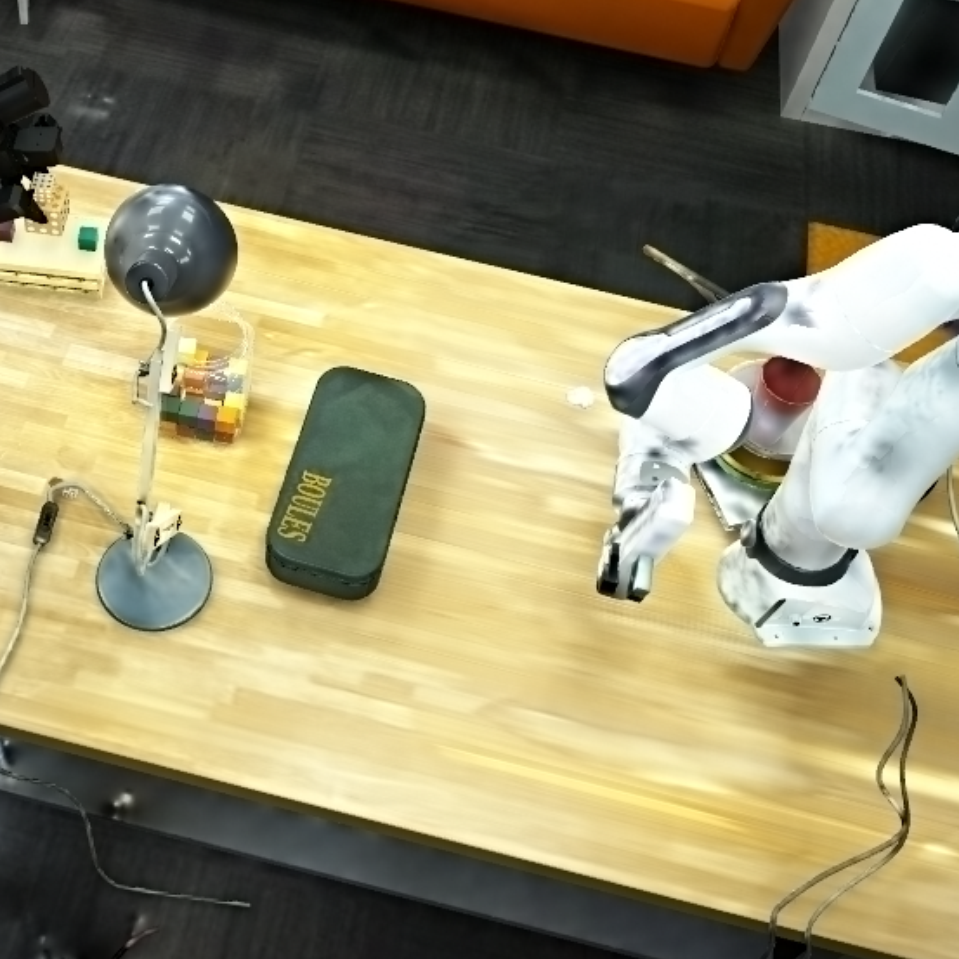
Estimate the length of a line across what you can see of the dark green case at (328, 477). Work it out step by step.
Real size ≈ 15.8 cm
Edges: (287, 466), (402, 498)
Size in pixels = √((402 - 287)² + (498 - 466)²) = 119 px
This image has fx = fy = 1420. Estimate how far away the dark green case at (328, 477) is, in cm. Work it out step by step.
Depth = focal length · real size / size in pixels = 1420 · 15.8 / 119 = 188.5 cm
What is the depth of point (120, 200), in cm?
225.0
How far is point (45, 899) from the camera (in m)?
2.293
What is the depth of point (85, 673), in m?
1.768
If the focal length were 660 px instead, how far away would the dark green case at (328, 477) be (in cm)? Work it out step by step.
Depth = focal length · real size / size in pixels = 660 · 15.8 / 119 = 87.6 cm
